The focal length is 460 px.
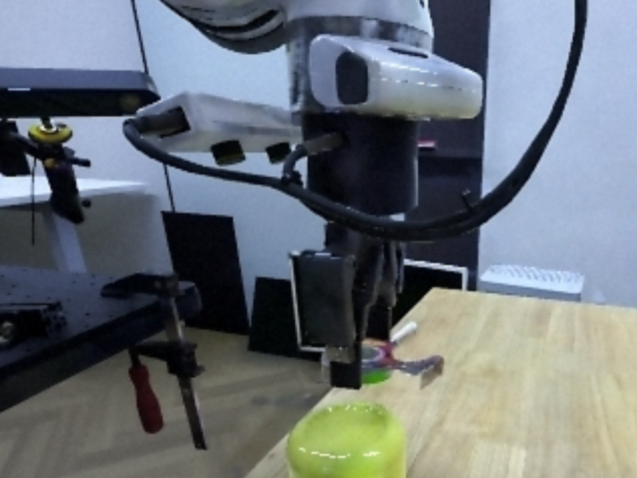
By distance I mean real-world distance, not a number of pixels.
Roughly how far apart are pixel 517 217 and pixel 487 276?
31.3 centimetres

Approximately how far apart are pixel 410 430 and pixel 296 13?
37.0 cm

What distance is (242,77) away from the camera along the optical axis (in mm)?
2166

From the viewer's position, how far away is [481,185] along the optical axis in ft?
5.62

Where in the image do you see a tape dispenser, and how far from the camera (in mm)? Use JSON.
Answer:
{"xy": [410, 380], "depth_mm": 307}

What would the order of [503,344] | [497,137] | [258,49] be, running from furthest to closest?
[497,137] → [503,344] → [258,49]

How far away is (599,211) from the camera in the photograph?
1.50m

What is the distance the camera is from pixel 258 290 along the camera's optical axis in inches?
91.15

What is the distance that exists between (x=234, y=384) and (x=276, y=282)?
516 mm

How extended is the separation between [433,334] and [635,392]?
303mm

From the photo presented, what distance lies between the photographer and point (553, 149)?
1.56 metres

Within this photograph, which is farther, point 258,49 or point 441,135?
point 441,135

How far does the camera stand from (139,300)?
0.64 m

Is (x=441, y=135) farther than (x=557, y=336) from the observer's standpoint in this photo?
Yes

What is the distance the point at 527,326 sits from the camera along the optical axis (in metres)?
0.67

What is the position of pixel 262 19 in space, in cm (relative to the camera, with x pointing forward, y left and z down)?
(34.4, 2.4, -13.4)

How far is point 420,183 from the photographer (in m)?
1.84

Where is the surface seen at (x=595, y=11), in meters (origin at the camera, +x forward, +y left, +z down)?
(1.435, -0.906, -0.727)
